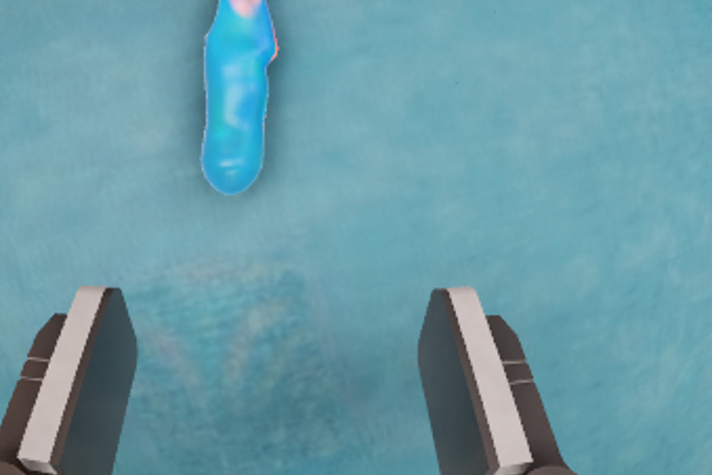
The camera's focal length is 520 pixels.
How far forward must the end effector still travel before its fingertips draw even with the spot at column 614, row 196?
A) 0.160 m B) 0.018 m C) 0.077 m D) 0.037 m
C
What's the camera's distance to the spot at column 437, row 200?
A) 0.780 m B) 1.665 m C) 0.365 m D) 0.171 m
D
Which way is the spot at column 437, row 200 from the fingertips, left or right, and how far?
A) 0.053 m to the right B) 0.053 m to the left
A
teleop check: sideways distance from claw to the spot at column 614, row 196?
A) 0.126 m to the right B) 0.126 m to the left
A
